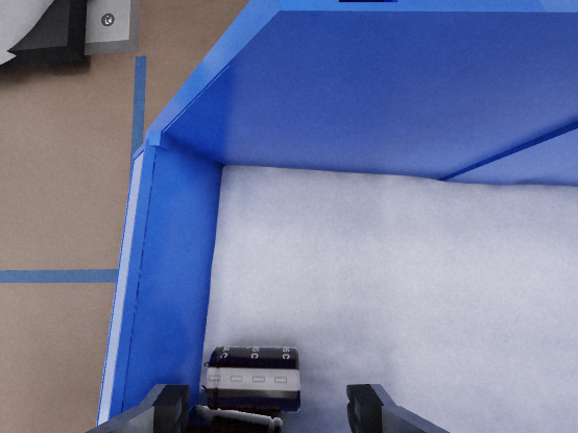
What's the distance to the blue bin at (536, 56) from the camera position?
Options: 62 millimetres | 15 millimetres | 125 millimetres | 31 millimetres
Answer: 62 millimetres
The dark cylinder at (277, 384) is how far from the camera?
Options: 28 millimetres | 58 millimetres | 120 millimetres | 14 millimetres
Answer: 120 millimetres
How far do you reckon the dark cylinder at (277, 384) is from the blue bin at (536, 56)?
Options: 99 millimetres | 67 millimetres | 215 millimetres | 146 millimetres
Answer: 146 millimetres
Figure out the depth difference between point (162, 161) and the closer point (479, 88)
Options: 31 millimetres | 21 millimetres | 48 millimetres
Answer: 48 millimetres
